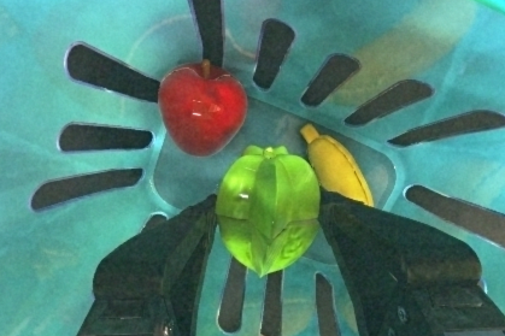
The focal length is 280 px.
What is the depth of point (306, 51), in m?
0.129
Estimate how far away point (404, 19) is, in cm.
8.7
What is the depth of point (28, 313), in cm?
11.9
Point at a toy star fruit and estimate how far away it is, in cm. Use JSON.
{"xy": [285, 183], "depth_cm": 12.0}
